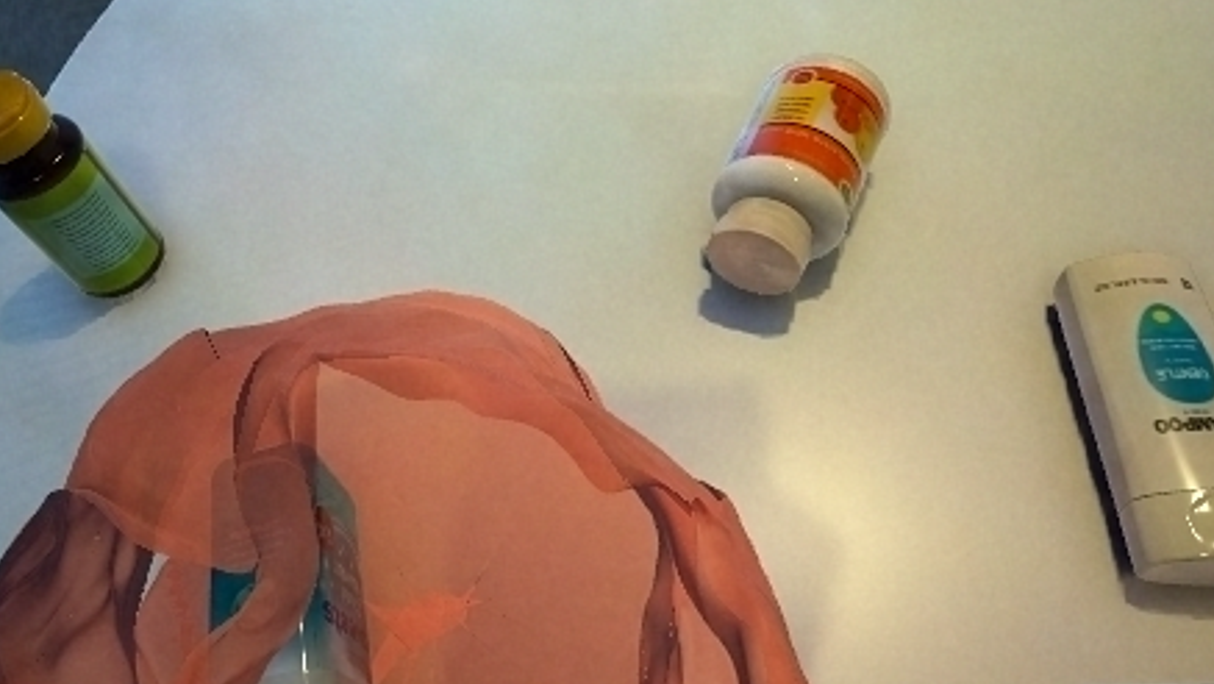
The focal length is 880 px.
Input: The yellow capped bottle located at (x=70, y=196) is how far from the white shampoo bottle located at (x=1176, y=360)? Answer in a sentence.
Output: The white shampoo bottle located at (x=1176, y=360) and the yellow capped bottle located at (x=70, y=196) are 438 millimeters apart.
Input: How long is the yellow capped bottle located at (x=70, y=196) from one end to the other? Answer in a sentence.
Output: Tip to tip, the yellow capped bottle located at (x=70, y=196) measures about 84 millimeters.
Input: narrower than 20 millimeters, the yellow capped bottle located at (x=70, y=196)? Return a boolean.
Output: False
